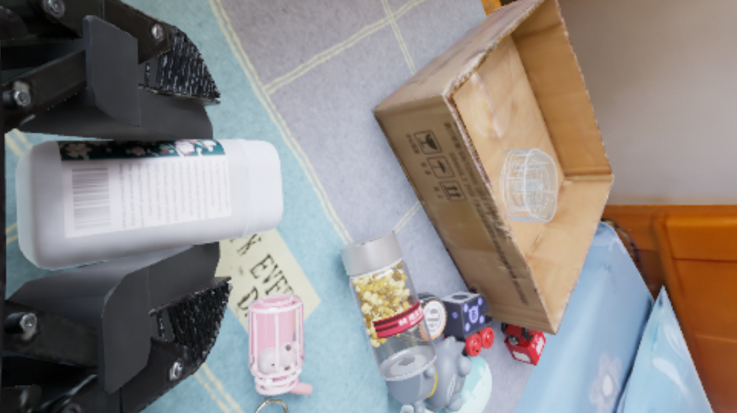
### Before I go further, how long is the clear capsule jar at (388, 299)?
70 mm.

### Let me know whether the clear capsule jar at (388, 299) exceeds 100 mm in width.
No.

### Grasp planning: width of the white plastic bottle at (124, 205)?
39 mm.

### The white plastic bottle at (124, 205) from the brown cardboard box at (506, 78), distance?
419 mm.

